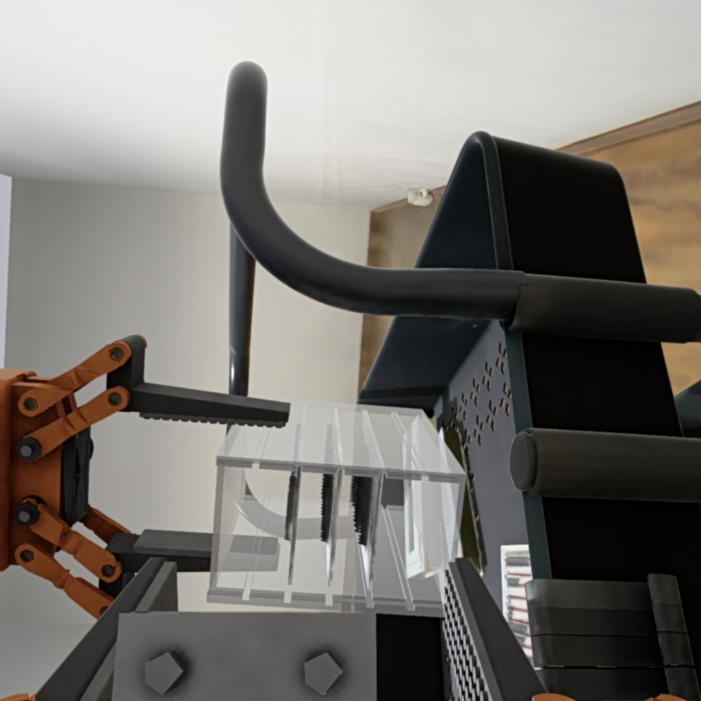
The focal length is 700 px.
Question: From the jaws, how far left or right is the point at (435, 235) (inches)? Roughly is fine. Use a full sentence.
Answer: Taken left-right from the claw, the point at (435, 235) is located 2 in right.

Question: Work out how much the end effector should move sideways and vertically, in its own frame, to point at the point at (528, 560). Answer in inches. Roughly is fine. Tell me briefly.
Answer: Move the gripper 4 in right and 3 in down.

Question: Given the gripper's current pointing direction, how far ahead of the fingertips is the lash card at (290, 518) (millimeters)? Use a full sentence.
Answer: The fingertips would draw level with the lash card at (290, 518) after a forward move of 97 mm.

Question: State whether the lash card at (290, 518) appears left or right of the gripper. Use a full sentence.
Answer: With respect to the fingers, the lash card at (290, 518) is located on the left.

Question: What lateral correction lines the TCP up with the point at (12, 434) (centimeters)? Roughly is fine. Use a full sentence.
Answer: To line the gripper up with the point at (12, 434), it needs to move 13 cm left.

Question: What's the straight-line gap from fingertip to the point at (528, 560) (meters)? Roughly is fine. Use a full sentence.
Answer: The distance separating the point at (528, 560) from the fingertips is 0.22 m.

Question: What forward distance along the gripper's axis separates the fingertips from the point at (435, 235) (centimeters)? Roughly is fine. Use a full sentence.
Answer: The remaining forward travel before the fingers are even with the point at (435, 235) is 21 cm.

